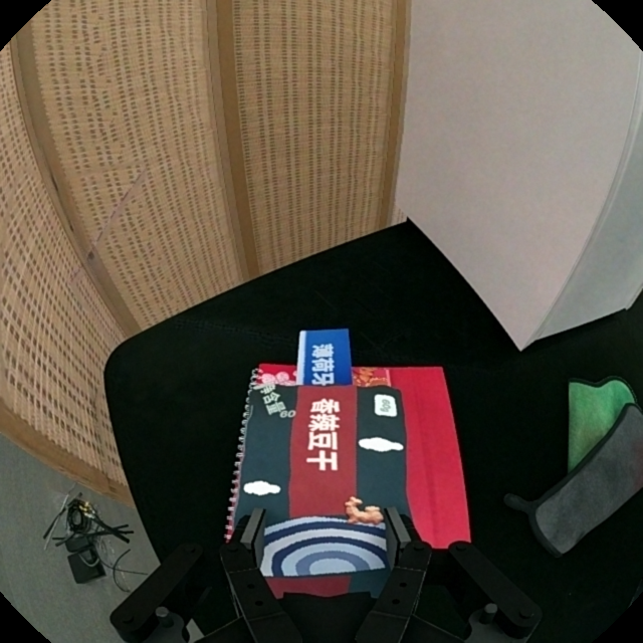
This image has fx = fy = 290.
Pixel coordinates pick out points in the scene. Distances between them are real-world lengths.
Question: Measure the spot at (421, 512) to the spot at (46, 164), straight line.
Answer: around 29.5 inches

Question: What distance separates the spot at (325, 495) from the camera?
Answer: around 5.4 inches

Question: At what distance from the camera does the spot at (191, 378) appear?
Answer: around 11.7 inches

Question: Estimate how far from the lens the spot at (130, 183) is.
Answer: around 19.3 inches

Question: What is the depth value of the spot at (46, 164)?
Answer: around 11.8 inches

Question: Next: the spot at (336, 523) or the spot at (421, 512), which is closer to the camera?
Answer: the spot at (336, 523)

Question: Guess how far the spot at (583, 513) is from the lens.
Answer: around 6.0 inches

